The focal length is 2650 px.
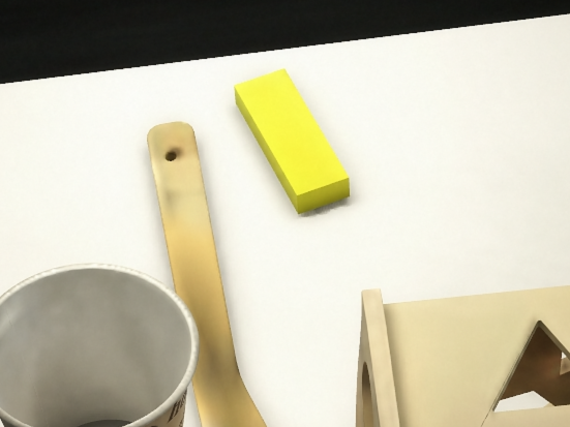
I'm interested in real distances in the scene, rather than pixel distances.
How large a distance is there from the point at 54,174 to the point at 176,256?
3.45 inches

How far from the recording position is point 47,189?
1.309m

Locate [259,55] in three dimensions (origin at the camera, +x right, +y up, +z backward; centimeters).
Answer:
(-1.3, 8.1, -135.8)

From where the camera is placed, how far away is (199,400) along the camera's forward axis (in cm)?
122.1

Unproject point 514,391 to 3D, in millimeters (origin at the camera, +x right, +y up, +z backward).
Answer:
(99, -77, -1148)

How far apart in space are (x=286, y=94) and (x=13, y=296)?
0.787 ft

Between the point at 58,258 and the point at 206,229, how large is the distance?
0.073m

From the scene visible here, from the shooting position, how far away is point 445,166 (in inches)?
51.58

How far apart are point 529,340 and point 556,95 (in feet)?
0.899

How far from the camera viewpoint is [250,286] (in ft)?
4.164

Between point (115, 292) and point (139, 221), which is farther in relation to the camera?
point (139, 221)

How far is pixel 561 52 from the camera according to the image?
135.3cm

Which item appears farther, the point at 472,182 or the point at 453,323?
the point at 472,182

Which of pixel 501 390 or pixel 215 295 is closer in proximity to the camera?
pixel 501 390

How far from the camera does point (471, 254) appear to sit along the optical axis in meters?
1.277

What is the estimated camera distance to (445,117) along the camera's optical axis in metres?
1.329

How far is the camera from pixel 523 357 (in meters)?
1.128
